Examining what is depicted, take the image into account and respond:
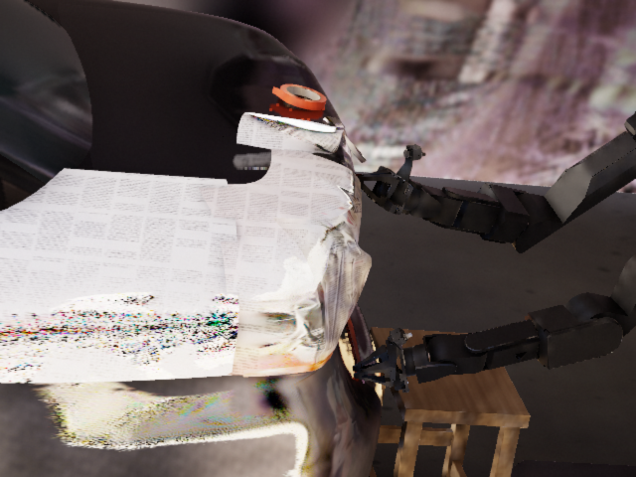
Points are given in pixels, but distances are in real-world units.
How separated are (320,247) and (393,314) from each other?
2398mm

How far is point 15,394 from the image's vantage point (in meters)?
4.11

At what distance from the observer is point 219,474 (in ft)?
14.07

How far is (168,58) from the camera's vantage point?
16.579 feet

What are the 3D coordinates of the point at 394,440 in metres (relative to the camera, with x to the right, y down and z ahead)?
(0.177, 0.472, 5.491)

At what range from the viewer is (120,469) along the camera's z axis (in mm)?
4208

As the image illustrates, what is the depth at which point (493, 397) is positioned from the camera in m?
5.16

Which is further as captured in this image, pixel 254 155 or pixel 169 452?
pixel 254 155

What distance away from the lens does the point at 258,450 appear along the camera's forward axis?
4.30 m

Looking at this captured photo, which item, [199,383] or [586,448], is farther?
[586,448]

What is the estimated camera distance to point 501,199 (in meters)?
4.97

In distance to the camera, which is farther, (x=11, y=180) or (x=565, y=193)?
(x=565, y=193)

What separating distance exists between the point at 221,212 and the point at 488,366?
2.223ft

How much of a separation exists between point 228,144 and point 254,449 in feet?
2.15

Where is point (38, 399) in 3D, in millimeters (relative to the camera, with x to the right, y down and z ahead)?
(-490, 283, 4125)

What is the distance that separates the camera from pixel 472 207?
16.042ft

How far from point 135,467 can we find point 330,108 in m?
1.05
